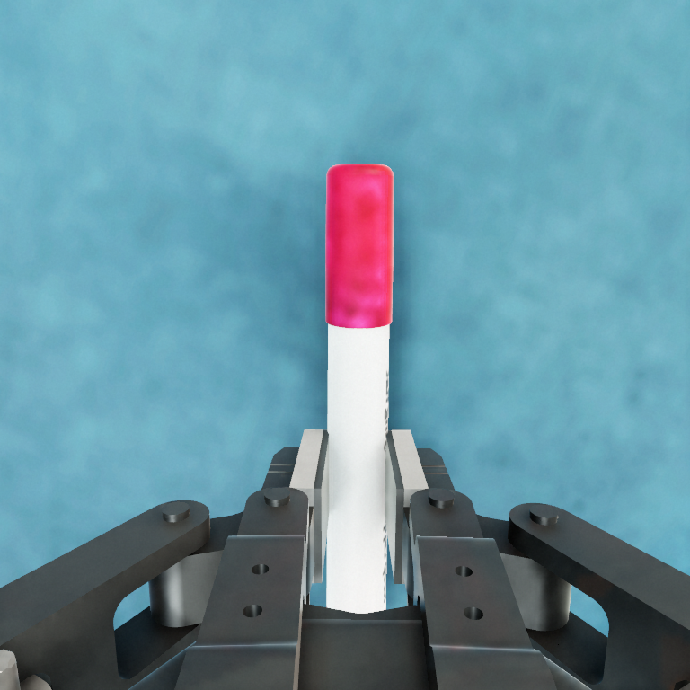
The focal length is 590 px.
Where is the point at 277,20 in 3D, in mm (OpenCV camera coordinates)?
(-18, -86, 157)

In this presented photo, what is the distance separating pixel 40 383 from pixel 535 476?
0.15m

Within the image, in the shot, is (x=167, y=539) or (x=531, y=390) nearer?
(x=167, y=539)

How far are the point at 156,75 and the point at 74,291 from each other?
0.211ft

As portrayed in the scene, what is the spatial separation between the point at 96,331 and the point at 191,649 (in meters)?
0.13

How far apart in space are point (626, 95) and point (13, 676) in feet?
0.59

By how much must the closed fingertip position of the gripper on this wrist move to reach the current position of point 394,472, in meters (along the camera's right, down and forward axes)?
(0.008, -0.006, -0.024)

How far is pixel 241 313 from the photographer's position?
173 millimetres

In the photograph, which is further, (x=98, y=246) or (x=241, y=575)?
(x=98, y=246)

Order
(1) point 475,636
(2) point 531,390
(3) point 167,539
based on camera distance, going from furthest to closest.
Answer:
(2) point 531,390 > (3) point 167,539 > (1) point 475,636

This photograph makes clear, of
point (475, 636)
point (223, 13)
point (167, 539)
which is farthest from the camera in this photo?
point (223, 13)

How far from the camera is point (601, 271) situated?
6.68 inches

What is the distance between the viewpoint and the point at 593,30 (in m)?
0.16

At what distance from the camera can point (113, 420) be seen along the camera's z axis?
179mm

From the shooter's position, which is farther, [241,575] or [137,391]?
[137,391]

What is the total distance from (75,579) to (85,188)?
4.49 inches

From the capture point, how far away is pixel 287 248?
0.554 ft

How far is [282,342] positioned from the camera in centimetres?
17.4

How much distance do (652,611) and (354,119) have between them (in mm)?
132

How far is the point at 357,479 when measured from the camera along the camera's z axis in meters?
0.15

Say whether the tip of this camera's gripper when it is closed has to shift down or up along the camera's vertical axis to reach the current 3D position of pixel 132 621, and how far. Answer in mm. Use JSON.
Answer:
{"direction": "down", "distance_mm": 17}

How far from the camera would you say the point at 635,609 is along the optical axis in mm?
87

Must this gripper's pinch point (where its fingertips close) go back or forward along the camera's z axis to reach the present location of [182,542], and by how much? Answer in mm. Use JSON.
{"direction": "back", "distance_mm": 51}

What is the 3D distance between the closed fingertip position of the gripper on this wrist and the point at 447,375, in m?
0.04

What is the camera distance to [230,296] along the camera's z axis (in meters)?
0.17

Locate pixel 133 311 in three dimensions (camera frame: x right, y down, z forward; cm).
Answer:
(-6.1, -1.0, 17.3)

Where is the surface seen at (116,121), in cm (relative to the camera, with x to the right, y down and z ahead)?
(-6.2, -6.1, 16.2)
